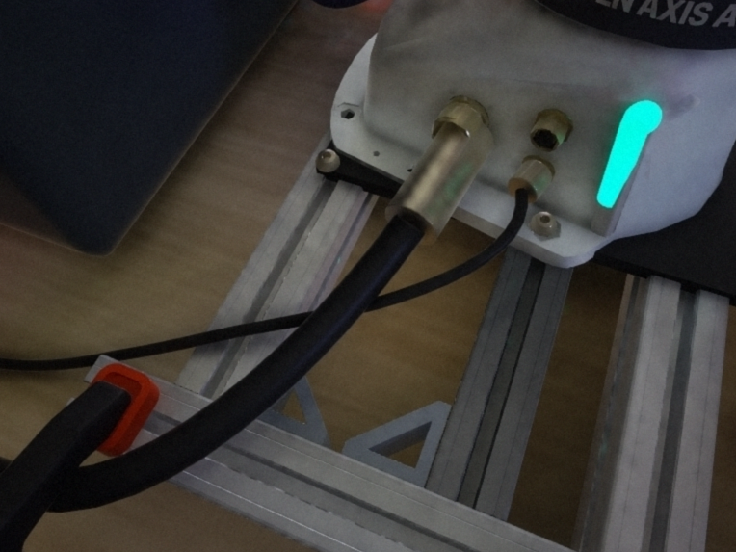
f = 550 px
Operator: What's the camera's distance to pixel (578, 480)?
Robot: 27 cm
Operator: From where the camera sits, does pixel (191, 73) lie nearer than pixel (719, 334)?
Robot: No
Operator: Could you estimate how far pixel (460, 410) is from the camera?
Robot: 24 cm
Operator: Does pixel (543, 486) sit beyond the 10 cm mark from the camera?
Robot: Yes
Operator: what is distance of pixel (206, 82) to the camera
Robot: 34 cm
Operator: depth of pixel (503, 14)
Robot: 23 cm
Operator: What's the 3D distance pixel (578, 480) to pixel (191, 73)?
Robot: 30 cm
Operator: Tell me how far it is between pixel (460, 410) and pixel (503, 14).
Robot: 17 cm
